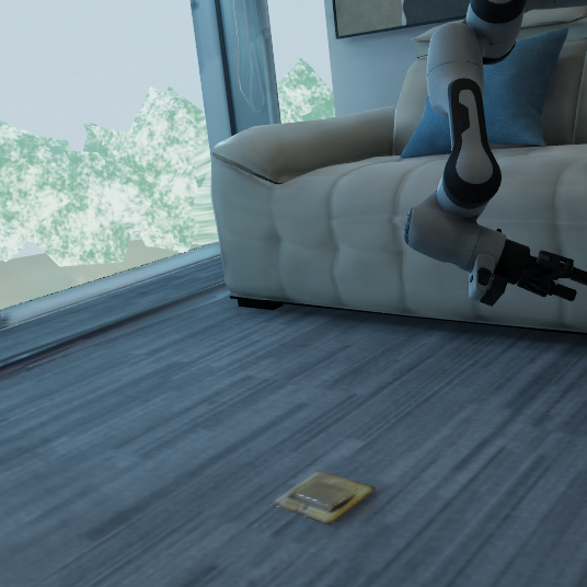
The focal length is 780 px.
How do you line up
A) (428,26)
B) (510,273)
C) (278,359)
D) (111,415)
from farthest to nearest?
1. (428,26)
2. (278,359)
3. (111,415)
4. (510,273)

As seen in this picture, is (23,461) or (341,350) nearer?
(23,461)

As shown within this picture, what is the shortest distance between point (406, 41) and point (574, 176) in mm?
1410

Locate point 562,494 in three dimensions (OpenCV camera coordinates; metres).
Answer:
(0.394, 0.294, 1.159)

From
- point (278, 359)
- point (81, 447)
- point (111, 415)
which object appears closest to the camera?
point (81, 447)

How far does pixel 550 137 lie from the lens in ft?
7.265

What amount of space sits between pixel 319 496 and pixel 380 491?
0.096 metres

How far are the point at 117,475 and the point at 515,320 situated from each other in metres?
0.942

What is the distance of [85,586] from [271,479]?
0.348m

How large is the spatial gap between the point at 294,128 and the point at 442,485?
1.362 m

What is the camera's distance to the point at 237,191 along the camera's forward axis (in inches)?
86.74

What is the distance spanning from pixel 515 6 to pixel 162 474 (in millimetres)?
1076

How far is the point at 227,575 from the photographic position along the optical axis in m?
1.058

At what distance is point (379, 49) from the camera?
115.58 inches

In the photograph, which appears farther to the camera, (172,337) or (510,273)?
(172,337)

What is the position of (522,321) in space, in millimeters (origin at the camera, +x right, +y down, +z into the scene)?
(519, 62, 1765)

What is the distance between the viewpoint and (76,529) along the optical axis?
121.5 cm

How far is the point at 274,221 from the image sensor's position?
2135 millimetres

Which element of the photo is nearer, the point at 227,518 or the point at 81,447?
the point at 227,518

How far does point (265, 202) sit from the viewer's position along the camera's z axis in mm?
2147

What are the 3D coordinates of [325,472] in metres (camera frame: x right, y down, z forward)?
(0.053, 0.294, 1.296)

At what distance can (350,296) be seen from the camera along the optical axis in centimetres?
204.0

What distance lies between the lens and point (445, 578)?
1.001 meters
